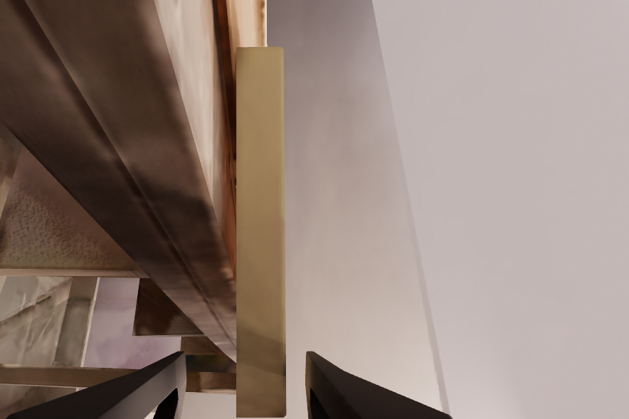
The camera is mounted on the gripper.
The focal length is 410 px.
(1) Along the line the hand is pointing, how far ahead of the fingertips does the surface at (x=260, y=157) lie?
Solution: About 1.4 cm.
(2) on the wrist cam picture how far up or down is the surface at (x=134, y=245) from where the fingers aim
Solution: 4.1 cm up.
(3) Which side of the fingers is the surface at (x=277, y=141) on, and how far over?
Solution: 1.2 cm right.
(4) From the tips of the fingers, how far forward along the approach axis is the surface at (x=277, y=141)?
Solution: About 1.6 cm.
(5) Within 3 cm, is the end effector aimed at the surface at (x=260, y=157)? Answer yes or no.
Solution: No.
(6) Looking at this photo, what's the depth of the surface at (x=134, y=245)?
Solution: About 16.7 cm.
(7) Gripper frame: the surface at (x=277, y=141)'s up/down offset from the tool axis?
Solution: 8.3 cm up.
(8) How far left or right should I steer the arm to line up with the surface at (x=134, y=245)?
Solution: 4.6 cm left.
